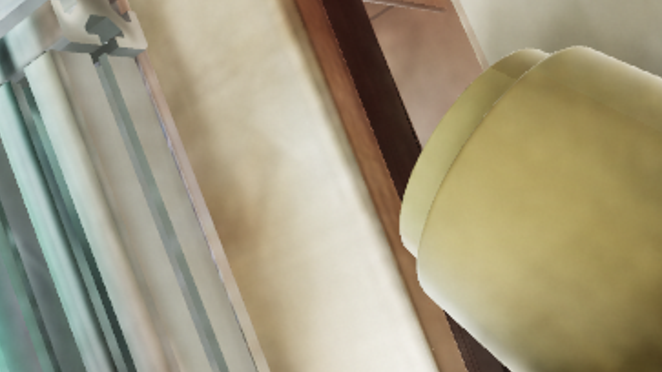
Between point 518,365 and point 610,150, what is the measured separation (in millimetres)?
41

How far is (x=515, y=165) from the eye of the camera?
0.437 ft

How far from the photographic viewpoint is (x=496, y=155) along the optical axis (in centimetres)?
13.5

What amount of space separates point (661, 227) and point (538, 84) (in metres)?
0.034

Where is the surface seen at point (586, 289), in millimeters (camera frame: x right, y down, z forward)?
(40, 16, 123)

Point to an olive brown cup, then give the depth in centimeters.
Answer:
(619, 245), 12.1 centimeters

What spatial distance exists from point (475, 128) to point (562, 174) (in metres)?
0.018

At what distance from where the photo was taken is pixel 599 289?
12.2 cm

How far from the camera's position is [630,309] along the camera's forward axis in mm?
119

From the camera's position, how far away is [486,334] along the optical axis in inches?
5.69

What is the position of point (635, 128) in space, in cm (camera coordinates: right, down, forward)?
(4.9, -0.9, 12.9)

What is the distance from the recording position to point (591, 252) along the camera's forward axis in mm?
123

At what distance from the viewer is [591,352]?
0.407ft

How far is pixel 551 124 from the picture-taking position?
133 mm

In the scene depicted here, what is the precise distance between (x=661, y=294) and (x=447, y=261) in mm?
38
